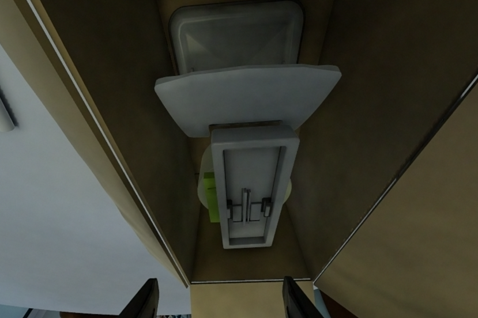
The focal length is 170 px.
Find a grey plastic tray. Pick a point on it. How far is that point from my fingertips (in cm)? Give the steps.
Where the fingertips would meet: at (222, 289), depth ≈ 9.5 cm
Grey plastic tray: at (260, 157), depth ≈ 13.1 cm
Forward = object depth - fingertip depth = 13.1 - 9.5 = 3.6 cm
Right of the fingertips ≈ 2.9 cm
Down from the fingertips ≈ -7.0 cm
Total distance = √(forward² + right² + down²) = √(3.6² + 2.9² + (-7.0)²) = 8.4 cm
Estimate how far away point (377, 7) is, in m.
0.090
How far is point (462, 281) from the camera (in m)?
0.088
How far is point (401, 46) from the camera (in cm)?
7.9
